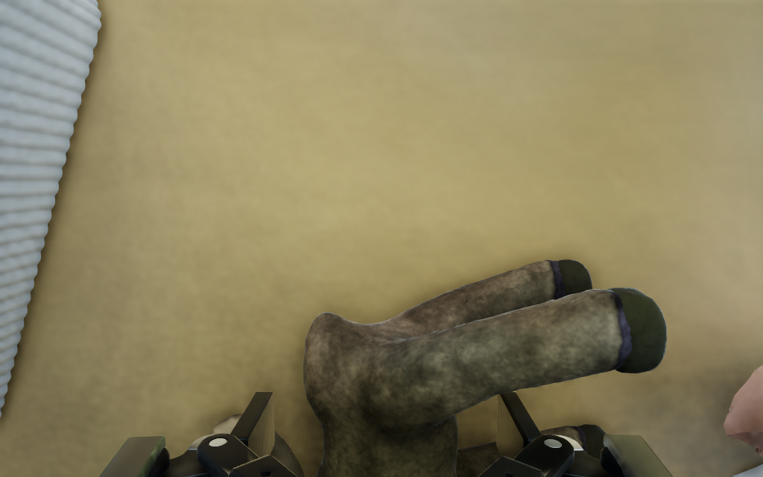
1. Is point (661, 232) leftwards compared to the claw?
No.
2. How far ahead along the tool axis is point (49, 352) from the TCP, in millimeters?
13
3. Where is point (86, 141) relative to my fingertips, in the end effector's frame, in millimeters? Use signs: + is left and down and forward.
(+123, -108, +10)
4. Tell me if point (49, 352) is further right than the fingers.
No.
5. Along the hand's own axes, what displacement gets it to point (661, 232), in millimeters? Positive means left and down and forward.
(-116, -70, +9)
